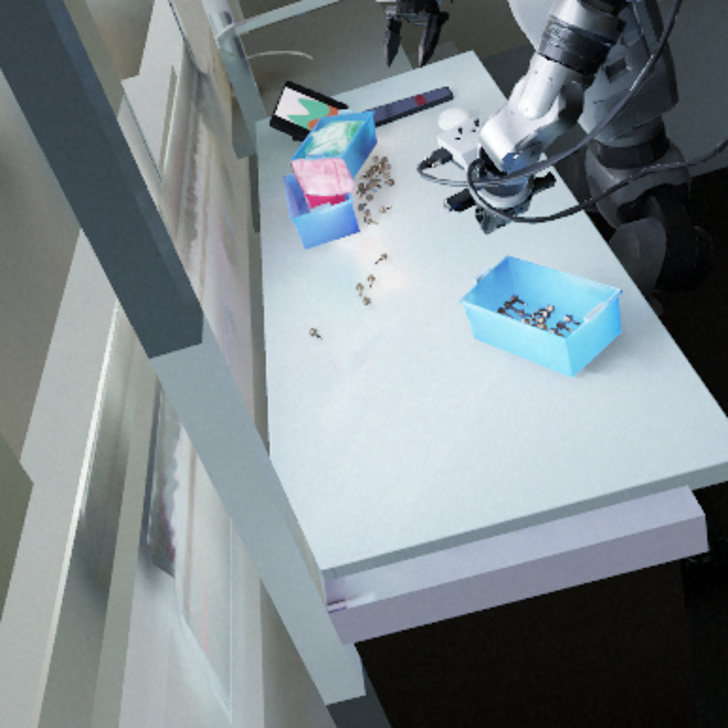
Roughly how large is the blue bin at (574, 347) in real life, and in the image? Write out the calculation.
True size ≈ 15.9 cm
Opposite edges: (469, 291), (613, 339)
Size in the image = √((613 − 469)² + (339 − 291)²) = 152 px
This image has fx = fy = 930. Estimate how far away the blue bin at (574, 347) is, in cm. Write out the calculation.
Depth = focal length × true size / size in the image = 930 × 15.9 / 152 = 97.3 cm
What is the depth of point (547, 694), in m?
1.05
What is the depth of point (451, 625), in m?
0.97
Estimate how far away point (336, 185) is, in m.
1.31
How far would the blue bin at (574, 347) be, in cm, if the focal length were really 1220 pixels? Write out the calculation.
Depth = focal length × true size / size in the image = 1220 × 15.9 / 152 = 127.6 cm
